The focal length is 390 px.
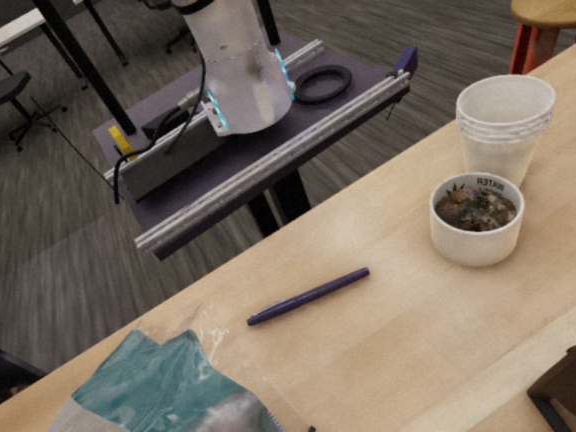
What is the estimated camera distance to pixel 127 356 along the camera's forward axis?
0.314 m

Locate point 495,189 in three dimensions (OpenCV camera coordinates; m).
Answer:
(0.208, -0.027, 0.416)

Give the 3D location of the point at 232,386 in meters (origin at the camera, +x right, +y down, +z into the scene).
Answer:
(-0.035, 0.107, 0.244)

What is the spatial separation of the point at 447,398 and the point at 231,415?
0.201 m

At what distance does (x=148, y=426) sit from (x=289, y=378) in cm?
18.2

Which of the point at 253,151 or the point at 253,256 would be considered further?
the point at 253,151

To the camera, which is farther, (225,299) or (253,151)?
(253,151)

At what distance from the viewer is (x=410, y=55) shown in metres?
0.826

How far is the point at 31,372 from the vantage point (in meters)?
1.223

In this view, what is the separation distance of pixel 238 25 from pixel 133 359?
513 mm

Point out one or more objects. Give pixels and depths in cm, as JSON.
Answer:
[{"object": "purple-blue pen", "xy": [265, 316], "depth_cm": 42.1}, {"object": "small white mug", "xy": [488, 243], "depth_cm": 37.8}]

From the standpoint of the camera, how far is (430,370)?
356mm

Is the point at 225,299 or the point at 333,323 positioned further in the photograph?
the point at 225,299

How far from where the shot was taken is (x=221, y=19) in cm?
58.9

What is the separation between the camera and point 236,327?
434mm

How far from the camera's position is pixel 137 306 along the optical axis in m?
1.835

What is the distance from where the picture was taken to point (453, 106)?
2111mm

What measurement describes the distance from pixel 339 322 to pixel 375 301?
4.3cm
